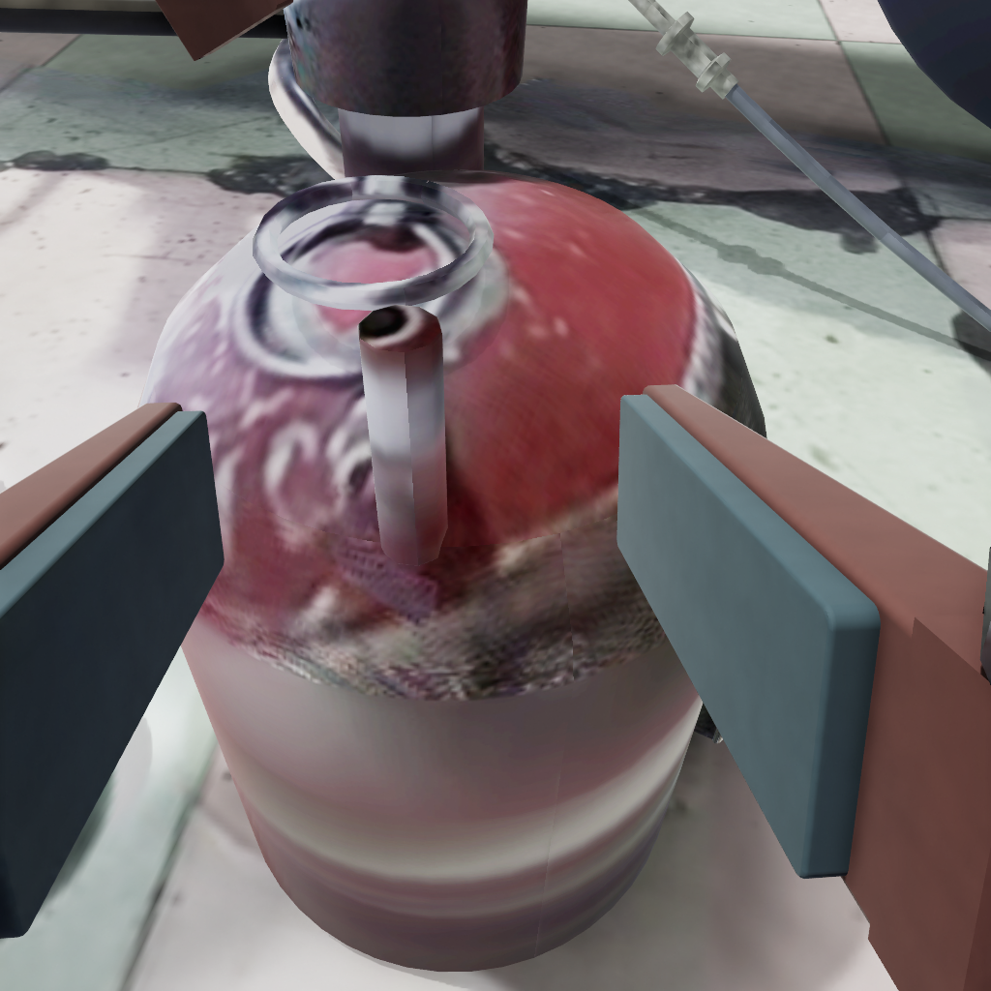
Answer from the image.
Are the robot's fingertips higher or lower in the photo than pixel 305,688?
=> higher
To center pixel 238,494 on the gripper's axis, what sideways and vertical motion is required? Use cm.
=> 2.7 to the left / 0.9 down
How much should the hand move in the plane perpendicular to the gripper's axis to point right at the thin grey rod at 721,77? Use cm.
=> 13.3 to the right / 8.0 up
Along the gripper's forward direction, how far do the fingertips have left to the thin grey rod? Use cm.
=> 32.1
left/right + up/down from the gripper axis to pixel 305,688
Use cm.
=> 1.9 to the left / 4.1 down
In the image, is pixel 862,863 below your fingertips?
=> yes
